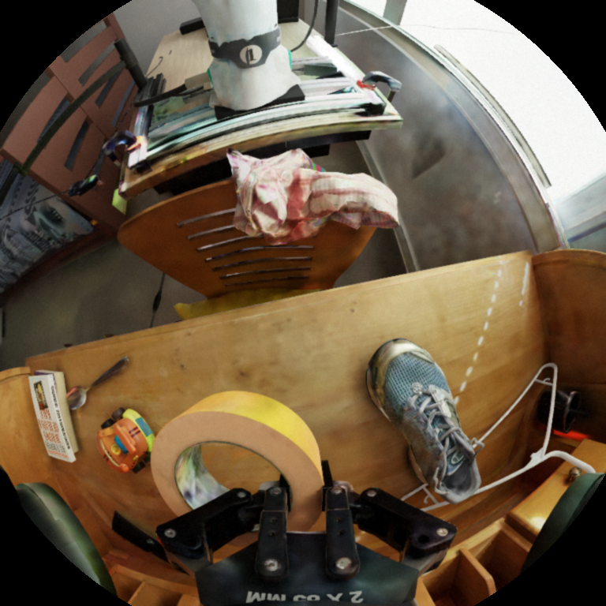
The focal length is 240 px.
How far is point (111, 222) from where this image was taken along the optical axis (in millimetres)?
918

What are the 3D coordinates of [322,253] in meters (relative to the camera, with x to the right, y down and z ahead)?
(0.039, -0.099, 0.475)

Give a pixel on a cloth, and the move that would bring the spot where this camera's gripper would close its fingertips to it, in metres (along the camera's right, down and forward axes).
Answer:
(287, 187), offset (-0.021, -0.267, 0.130)

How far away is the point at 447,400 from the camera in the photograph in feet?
0.805

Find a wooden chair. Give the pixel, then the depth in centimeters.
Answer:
(163, 232), 34.2 centimeters

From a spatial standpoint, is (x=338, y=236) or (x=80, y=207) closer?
(x=338, y=236)

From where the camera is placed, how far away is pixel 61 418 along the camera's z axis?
9.90 inches

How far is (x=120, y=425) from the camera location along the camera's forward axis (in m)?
0.244

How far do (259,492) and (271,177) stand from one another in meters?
0.290

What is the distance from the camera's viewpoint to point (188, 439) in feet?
0.380

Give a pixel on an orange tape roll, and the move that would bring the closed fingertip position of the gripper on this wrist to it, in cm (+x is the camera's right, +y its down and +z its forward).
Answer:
(254,412), offset (-3.0, -5.9, -1.7)

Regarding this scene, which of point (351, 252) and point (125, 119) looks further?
point (125, 119)

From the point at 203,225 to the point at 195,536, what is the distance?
1.284 feet

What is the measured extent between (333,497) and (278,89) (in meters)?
0.532

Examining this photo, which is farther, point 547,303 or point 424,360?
point 547,303

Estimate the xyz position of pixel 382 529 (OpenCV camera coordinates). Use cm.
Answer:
(4.3, 12.3, 8.4)

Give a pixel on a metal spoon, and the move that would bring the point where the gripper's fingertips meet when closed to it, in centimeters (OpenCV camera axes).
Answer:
(72, 402), offset (-44.1, 6.7, 13.3)

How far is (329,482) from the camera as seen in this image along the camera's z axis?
0.380 ft

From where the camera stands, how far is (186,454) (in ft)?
0.416

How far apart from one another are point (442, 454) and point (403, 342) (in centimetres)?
14.1

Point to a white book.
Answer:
[43, 383]

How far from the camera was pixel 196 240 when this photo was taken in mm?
387
